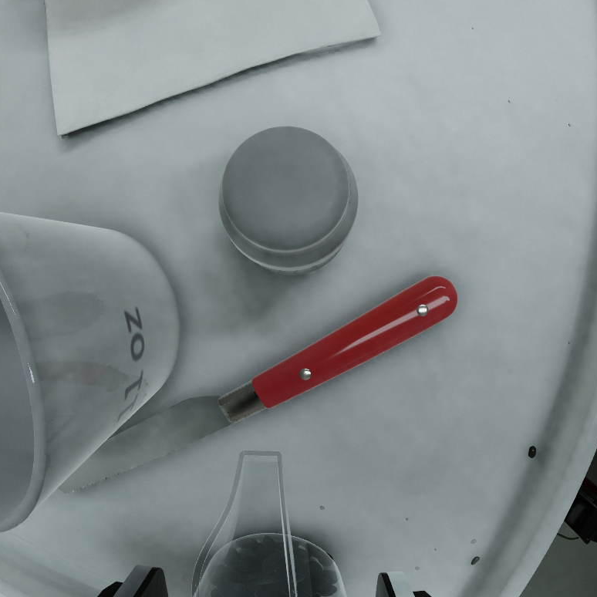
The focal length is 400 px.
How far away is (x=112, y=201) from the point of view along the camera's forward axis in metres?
0.152

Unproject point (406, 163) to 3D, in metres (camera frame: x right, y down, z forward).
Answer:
(0.043, -0.054, 0.150)

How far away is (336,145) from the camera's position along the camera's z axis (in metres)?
0.149

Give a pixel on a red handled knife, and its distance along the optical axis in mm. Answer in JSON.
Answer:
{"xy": [401, 321], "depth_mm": 142}

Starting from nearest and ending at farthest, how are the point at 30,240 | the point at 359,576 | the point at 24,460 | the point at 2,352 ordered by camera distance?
the point at 30,240
the point at 24,460
the point at 2,352
the point at 359,576

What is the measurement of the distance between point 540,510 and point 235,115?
224mm

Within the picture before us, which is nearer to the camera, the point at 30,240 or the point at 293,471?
the point at 30,240

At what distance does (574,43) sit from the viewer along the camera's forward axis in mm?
141

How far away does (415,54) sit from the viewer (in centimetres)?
14.5

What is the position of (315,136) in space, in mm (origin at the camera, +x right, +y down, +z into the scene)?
(4, -35, 82)

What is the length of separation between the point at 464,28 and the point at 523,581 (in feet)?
0.881

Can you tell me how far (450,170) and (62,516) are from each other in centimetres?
25.8

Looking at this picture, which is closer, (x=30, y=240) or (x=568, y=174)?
(x=30, y=240)

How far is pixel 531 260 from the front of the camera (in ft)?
0.500

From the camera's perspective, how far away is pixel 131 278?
11.8 cm

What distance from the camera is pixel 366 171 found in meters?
0.150

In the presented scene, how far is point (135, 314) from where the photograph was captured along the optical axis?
112 mm

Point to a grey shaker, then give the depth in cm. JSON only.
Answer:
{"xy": [345, 231], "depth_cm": 9.9}

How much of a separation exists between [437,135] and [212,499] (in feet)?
0.615
